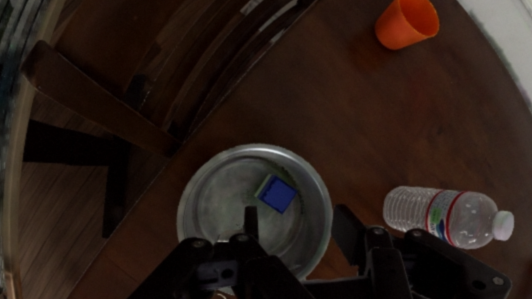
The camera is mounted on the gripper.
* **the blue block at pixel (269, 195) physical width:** 3 cm.
